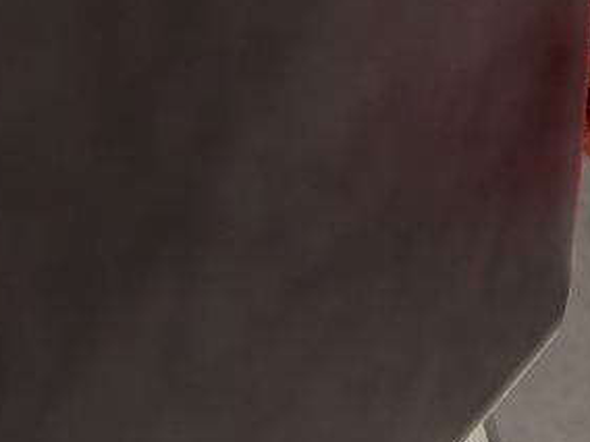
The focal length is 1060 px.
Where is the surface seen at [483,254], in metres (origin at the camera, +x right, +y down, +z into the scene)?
(0.013, 0.002, 0.072)

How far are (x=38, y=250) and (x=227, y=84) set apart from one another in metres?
0.012

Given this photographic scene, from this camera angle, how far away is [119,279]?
1.79 inches

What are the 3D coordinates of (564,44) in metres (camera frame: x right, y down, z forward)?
(0.019, -0.013, 0.076)

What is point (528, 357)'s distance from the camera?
0.081 m

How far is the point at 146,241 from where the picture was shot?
0.046m

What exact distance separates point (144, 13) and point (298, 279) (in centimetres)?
1.8

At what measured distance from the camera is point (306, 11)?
0.052 metres

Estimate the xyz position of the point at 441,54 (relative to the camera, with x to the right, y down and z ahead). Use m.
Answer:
(0.009, -0.010, 0.063)

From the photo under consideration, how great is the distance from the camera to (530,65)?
2.84 inches

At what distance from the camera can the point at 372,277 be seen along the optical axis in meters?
0.061

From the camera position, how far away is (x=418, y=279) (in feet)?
0.215

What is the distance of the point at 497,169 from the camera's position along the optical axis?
71 mm

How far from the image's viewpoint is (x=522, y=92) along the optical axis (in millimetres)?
72
